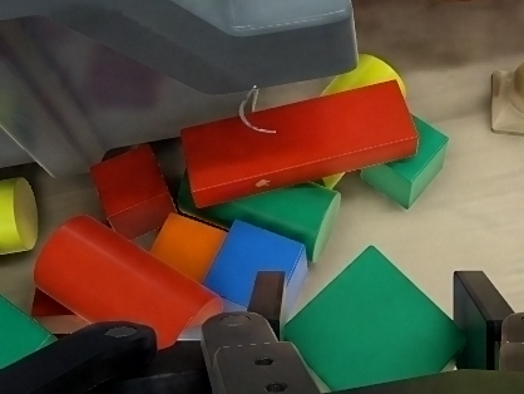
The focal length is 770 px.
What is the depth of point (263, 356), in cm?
10.7
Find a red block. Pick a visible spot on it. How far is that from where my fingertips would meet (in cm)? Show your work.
Where the fingertips would meet: at (369, 314), depth ≈ 18.1 cm
Red block: at (127, 188), depth ≈ 30.5 cm
Forward = object depth − fingertip depth = 30.5 − 18.1 = 12.4 cm
Right of the fingertips ≈ -8.8 cm
Down from the fingertips ≈ -1.3 cm
Straight-line distance = √(forward² + right² + down²) = √(12.4² + (-8.8)² + (-1.3)²) = 15.3 cm
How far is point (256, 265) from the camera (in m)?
0.282
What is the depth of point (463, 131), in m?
0.347
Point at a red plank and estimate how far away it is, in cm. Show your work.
Pixel: (228, 165)
Edge pixels: (186, 169), (409, 115)
Apparent size = √((409 − 186)² + (169 − 115)²) = 229 px
Real size ≈ 8.8 cm
Depth = focal length × real size / apparent size = 770 × 8.8 / 229 = 29.6 cm
